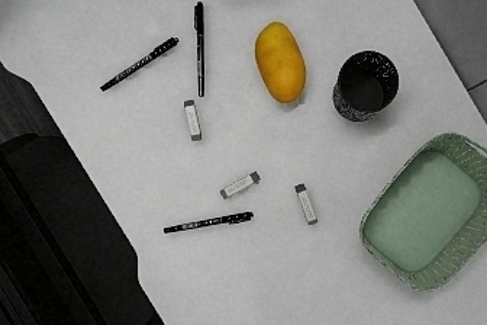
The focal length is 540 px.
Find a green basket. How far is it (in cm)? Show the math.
Position in the image: (402, 227)
Opposite edges: (397, 173), (481, 247)
Apparent span = √((481 - 397)² + (247 - 173)²) = 112 px
Physical span ≈ 17.1 cm
Depth = focal length · physical span / apparent span = 540 · 17.1 / 112 = 82.4 cm
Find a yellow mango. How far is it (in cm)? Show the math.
Position in the image: (277, 74)
Opposite edges: (265, 26), (295, 99)
Apparent span = √((295 - 265)² + (99 - 26)²) = 79 px
Physical span ≈ 11.8 cm
Depth = focal length · physical span / apparent span = 540 · 11.8 / 79 = 80.7 cm
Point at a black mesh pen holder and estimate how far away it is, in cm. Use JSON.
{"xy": [367, 93], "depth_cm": 84.1}
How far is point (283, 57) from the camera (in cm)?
79.2
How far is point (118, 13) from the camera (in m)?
0.842
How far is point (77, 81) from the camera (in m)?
0.848
